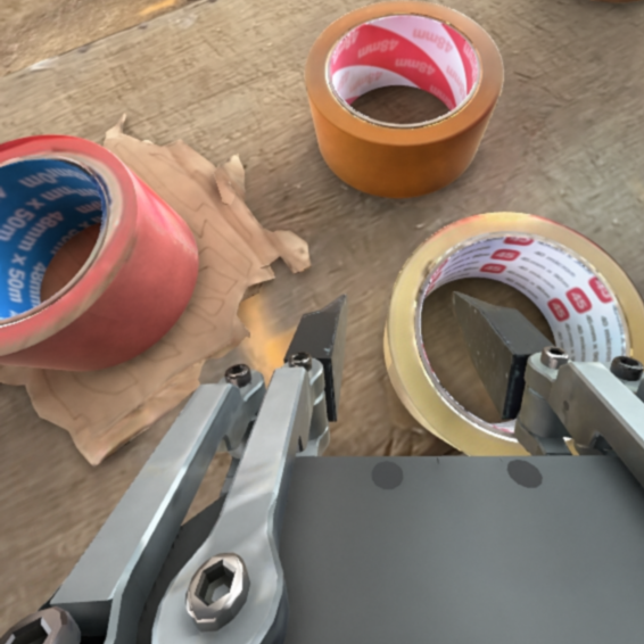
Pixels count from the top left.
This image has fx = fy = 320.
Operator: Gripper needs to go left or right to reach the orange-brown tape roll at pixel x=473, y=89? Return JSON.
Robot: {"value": "right"}
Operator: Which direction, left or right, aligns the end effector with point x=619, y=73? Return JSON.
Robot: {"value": "right"}
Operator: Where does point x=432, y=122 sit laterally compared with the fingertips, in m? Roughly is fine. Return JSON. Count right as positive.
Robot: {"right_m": 0.02}
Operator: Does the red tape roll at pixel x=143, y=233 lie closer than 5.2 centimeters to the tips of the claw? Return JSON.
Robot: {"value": false}
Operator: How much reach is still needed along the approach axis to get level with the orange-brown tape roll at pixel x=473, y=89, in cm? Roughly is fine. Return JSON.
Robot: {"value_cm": 6}
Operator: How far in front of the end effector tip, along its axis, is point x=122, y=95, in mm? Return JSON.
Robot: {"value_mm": 132}
